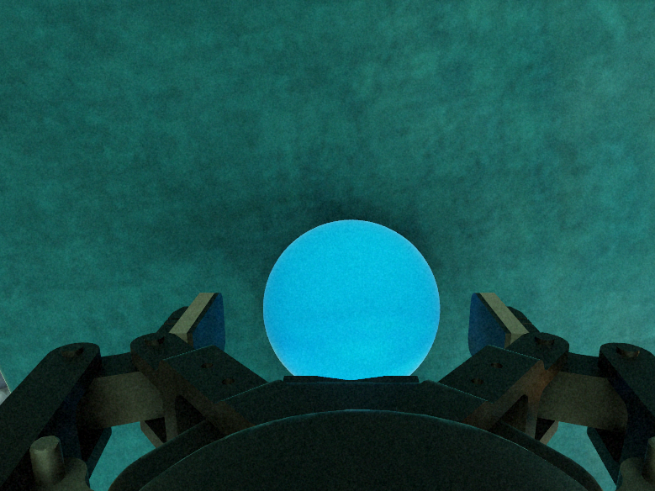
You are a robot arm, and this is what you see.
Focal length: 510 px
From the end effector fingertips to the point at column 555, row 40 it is 12 centimetres.
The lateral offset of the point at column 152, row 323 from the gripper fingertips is 8 centimetres left.
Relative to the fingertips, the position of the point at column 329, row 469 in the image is lower.
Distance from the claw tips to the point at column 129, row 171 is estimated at 10 centimetres.
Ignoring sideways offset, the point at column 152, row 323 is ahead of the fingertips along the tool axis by 3 centimetres.
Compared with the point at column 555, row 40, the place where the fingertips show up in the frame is lower.
